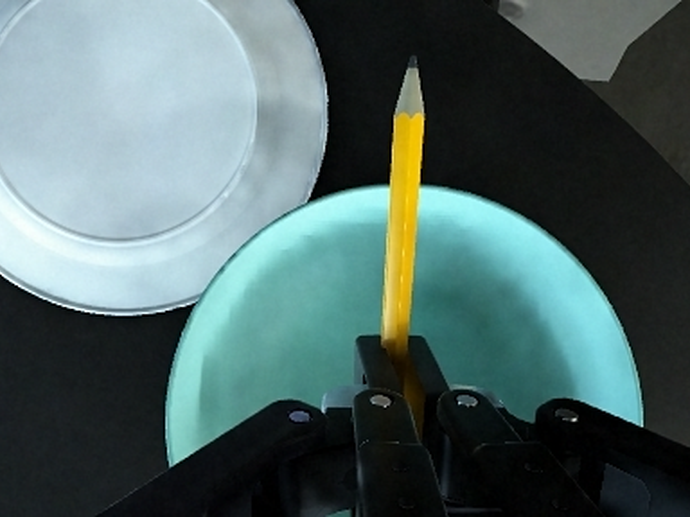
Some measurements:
- How far does the spot at pixel (351, 359) lie from the point of view of this shot?
- About 10.7 inches.
- Figure out whether the spot at pixel (67, 462) or the yellow pencil at pixel (399, 271) is nearer the camera.
- The yellow pencil at pixel (399, 271).
- Judge whether the spot at pixel (189, 354) lies more than 10 inches away from the camera.
- No.
- Guess how far the spot at pixel (150, 277) is from the lens.
- About 10.3 inches.
